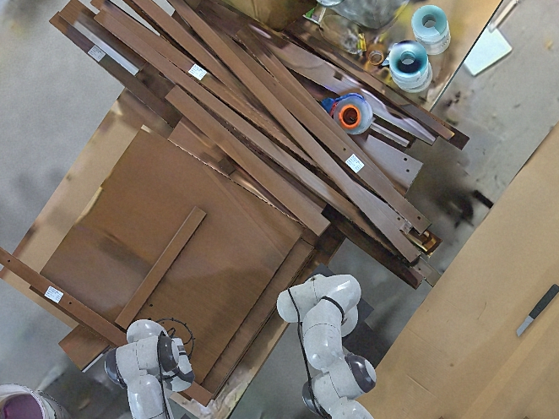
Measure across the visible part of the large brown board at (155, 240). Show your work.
Actual span ≈ 73.1 cm
Opposite edges: (92, 198), (254, 307)
Apparent span = √((254 − 92)² + (307 − 198)²) = 195 px
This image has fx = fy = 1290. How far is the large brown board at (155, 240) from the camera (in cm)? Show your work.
Depth = focal length × actual span ÷ apparent span = 1290 × 73.1 ÷ 195 = 483.6 cm
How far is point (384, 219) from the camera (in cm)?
444.9
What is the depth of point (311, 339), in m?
3.661
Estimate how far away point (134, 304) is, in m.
4.543
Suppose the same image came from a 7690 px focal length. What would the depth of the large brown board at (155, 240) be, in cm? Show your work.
Depth = focal length × actual span ÷ apparent span = 7690 × 73.1 ÷ 195 = 2882.8 cm
